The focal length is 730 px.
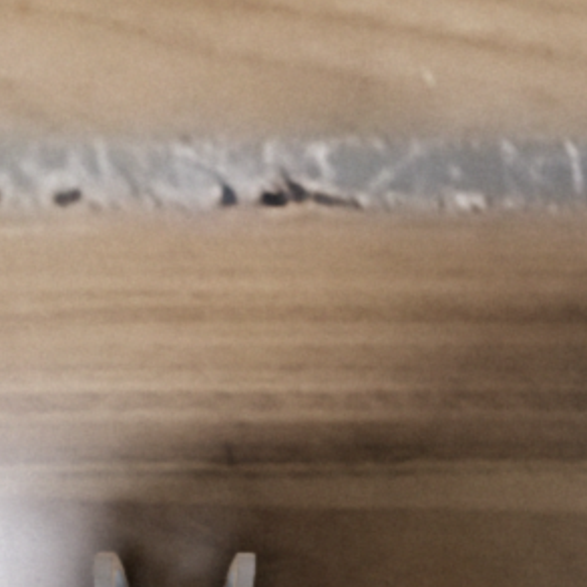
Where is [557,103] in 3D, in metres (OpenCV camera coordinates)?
(0.069, -0.051, 0.201)

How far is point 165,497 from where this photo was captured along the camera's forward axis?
0.18 meters

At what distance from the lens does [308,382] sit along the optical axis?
7.28 inches

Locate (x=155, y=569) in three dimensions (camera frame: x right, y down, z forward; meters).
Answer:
(-0.034, 0.066, 0.176)

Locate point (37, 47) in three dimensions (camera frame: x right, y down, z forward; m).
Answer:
(-0.068, -0.065, 0.184)

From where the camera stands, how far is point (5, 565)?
0.17m

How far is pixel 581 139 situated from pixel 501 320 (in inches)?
2.11

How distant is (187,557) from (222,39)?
133 millimetres

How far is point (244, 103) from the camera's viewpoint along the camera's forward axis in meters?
0.19

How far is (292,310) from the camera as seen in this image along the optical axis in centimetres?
18.6

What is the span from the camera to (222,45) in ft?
0.62

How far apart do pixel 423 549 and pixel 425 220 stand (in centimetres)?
8.2

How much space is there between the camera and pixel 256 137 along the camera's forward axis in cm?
18.9

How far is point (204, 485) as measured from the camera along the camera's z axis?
0.18m

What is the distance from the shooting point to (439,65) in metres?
0.20
